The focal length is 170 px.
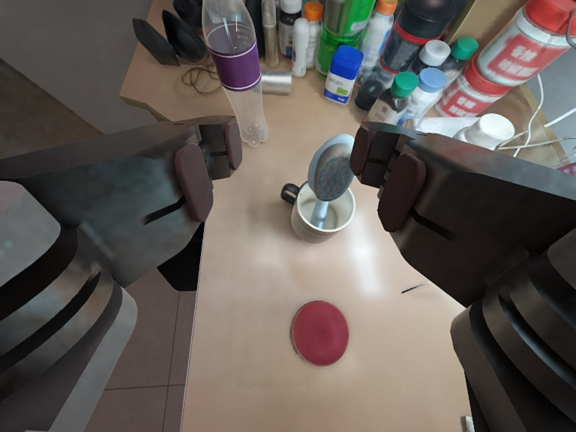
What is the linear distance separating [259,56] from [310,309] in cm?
63.4

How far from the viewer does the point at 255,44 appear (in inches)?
8.86

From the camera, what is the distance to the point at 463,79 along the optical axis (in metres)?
0.36

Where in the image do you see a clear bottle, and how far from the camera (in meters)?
(224,19), 0.190 meters

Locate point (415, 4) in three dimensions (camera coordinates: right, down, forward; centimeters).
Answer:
(24.8, -41.1, 32.7)

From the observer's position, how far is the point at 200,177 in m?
0.07

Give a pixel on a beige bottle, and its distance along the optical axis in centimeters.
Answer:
[269, 28], 39.1 centimeters

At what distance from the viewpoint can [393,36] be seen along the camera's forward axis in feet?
1.21

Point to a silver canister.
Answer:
(278, 82)

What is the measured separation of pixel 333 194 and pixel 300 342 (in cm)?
24.5

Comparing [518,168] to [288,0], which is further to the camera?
[288,0]

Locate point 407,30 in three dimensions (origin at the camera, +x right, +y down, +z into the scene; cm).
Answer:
(24.3, -37.8, 34.2)

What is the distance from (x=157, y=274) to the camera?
1028 millimetres

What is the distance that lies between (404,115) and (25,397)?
0.53 meters

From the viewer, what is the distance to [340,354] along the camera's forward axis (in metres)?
0.27

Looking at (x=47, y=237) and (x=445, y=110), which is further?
(x=445, y=110)

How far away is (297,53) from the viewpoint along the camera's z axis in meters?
0.40

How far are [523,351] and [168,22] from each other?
0.68 meters

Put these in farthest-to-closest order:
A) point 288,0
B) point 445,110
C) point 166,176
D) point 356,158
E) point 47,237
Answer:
point 445,110
point 288,0
point 356,158
point 166,176
point 47,237

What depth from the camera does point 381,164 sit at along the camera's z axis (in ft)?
0.34
